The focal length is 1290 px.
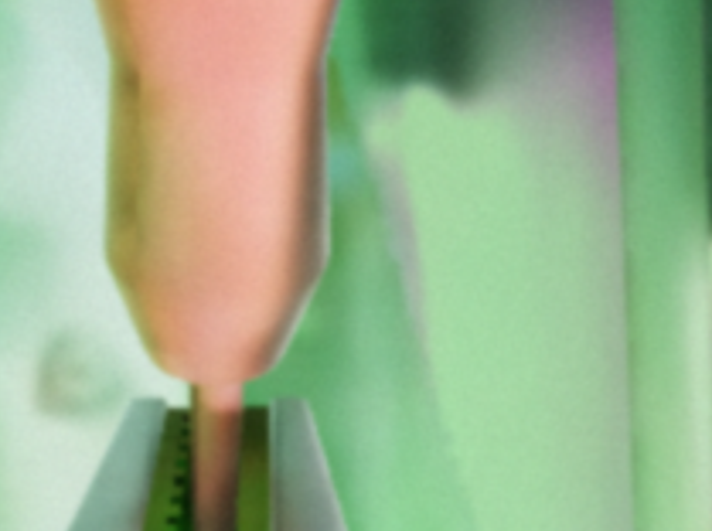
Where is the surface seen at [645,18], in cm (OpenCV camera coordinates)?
(3.4, -2.9, 15.1)

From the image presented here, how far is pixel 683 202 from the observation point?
0.144 m

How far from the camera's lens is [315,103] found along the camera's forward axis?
117mm

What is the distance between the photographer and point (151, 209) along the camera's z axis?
11.7 cm

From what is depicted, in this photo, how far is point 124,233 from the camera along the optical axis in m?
0.120

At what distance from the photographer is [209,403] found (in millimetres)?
133

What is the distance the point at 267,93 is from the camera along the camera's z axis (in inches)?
4.41

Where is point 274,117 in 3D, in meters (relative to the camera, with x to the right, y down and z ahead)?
(-0.007, -0.013, 0.113)

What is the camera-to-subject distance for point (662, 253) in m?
0.158

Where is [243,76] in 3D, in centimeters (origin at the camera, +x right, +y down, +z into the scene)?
(-1.0, -1.6, 11.1)

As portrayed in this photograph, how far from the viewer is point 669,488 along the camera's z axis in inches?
6.72

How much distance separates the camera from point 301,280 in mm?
121
